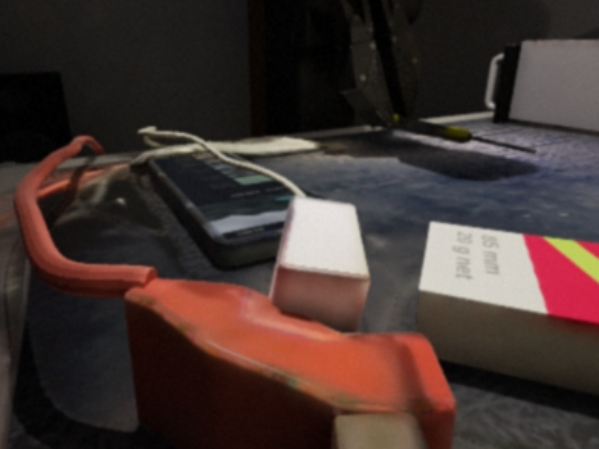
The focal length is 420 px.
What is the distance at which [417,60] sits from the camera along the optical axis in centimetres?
37.3

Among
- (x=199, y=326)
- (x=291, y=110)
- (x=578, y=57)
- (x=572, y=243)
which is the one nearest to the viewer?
(x=199, y=326)

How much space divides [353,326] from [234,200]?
139 millimetres

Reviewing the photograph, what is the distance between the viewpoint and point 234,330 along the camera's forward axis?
0.088m

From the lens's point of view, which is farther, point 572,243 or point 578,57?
point 578,57

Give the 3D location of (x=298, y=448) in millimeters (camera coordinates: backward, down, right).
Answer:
(-84, 43, -1)

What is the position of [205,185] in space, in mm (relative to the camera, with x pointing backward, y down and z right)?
(-254, -25, -61)

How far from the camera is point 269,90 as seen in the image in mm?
986

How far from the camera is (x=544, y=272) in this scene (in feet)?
0.466

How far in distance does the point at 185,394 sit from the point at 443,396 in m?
0.053

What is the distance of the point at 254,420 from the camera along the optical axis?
8.4 centimetres

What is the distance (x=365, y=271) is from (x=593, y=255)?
95 mm

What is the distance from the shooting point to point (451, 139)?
0.331 m

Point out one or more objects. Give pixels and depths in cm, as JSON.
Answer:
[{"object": "white phone charger", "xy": [320, 232], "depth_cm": 12.2}, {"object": "orange extension cord", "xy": [251, 370], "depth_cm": 8.0}]

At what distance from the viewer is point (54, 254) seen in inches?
4.20

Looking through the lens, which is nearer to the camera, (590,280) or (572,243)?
(590,280)

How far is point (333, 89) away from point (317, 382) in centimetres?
89.2

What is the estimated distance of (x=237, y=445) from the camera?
0.087m
